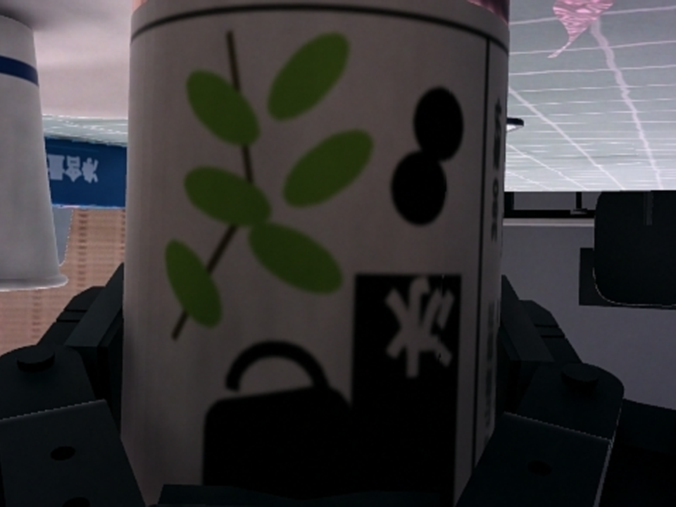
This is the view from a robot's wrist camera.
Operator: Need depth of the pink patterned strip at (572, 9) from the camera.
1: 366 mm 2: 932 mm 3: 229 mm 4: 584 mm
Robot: 3
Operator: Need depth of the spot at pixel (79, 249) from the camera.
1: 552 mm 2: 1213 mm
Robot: 2
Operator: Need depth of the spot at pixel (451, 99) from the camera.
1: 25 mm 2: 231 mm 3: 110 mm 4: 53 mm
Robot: 3
